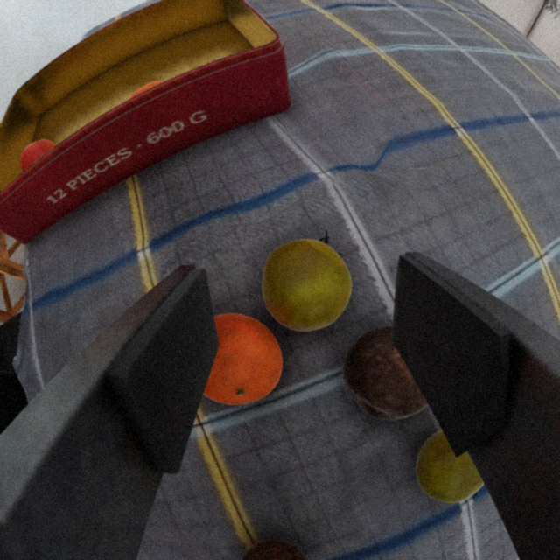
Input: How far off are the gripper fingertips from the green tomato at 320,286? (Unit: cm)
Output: 2.9 cm
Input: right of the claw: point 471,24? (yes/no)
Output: yes
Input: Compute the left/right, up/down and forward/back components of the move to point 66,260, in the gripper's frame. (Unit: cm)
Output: 15.0 cm to the left / 1.1 cm down / 8.2 cm forward
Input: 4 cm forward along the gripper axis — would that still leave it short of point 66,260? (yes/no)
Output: yes
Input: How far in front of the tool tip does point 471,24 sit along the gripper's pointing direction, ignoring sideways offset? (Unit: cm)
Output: 23.8 cm
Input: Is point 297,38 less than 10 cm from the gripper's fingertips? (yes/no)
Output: no
